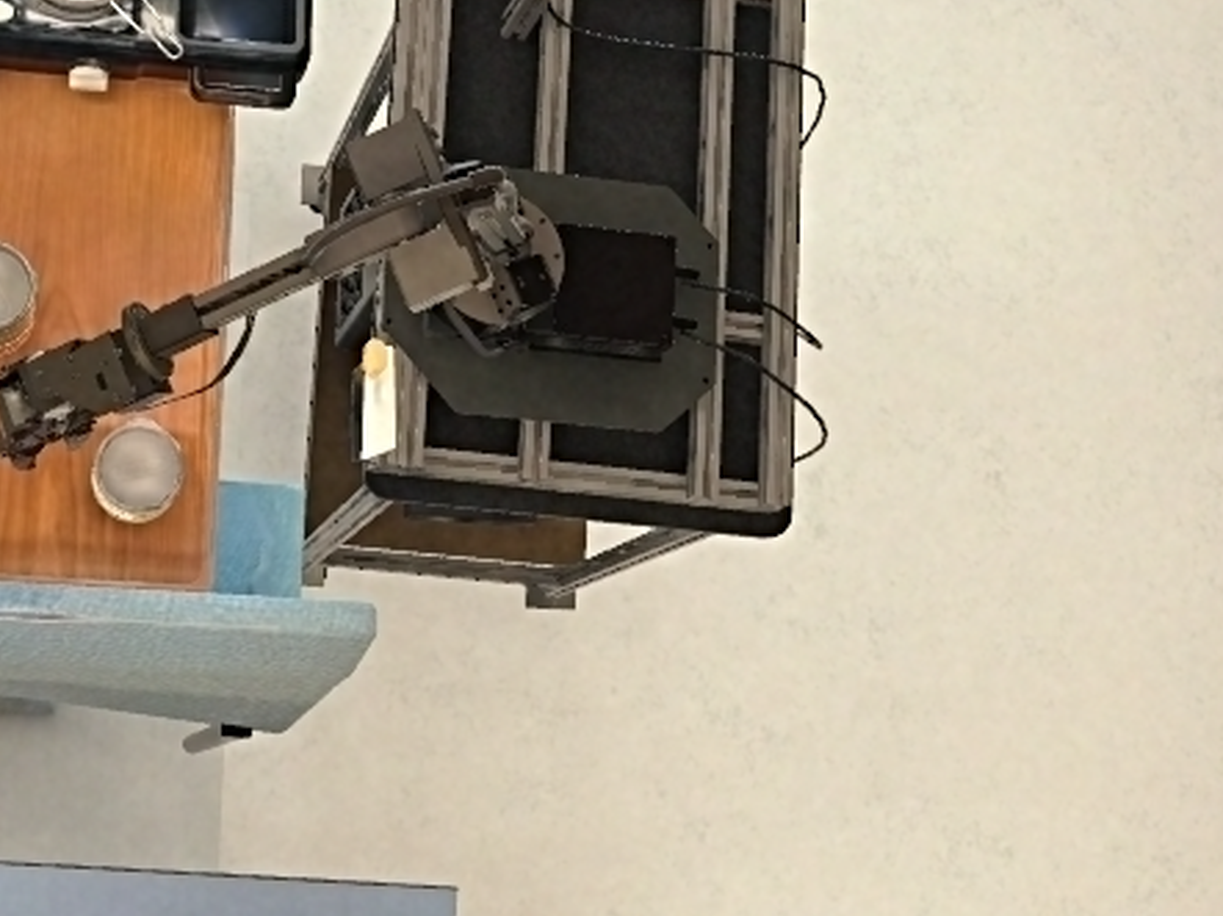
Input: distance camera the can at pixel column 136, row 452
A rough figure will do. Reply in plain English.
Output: The depth of the can at pixel column 136, row 452 is 1.3 meters.
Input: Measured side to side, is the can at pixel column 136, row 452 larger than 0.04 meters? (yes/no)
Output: yes
